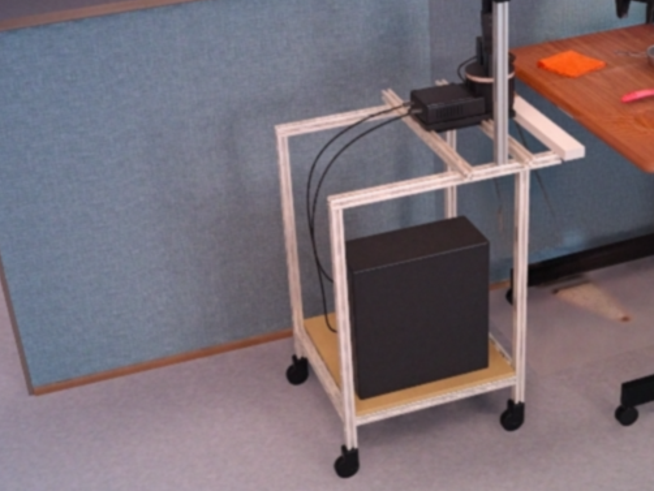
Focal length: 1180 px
Range to point (246, 353)? No need to be exact.

It's 2.8 meters away.

Range to point (340, 485)? No need to be exact.

It's 2.3 meters away.

Range to the orange towel at (571, 65)? No need to be exact.

It's 2.5 meters away.

Range to point (362, 387)? No need to be exact.

It's 2.3 meters away.

Range to point (59, 404)? No need to be exact.

It's 2.7 meters away.

Range to point (222, 377)? No need to be exact.

It's 2.7 meters away.

Please determine how far apart the orange towel at (571, 65) and point (610, 61) are. No need to be exact.

About 0.1 meters, straight-line.

